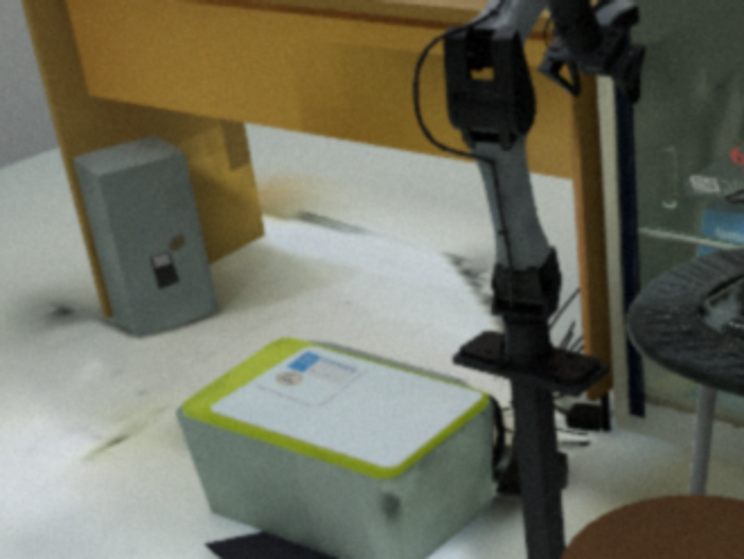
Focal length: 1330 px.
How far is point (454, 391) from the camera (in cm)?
229.3
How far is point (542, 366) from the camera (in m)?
1.787
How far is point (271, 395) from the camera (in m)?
2.322
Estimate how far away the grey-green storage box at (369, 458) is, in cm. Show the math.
True span ≈ 56.0 cm
Opposite edges: (192, 394), (490, 502)
Apparent span = √((490 - 192)² + (502 - 394)²) = 317 px
Distance from the camera = focal length · true span / apparent span = 1330 · 56.0 / 317 = 235.0 cm
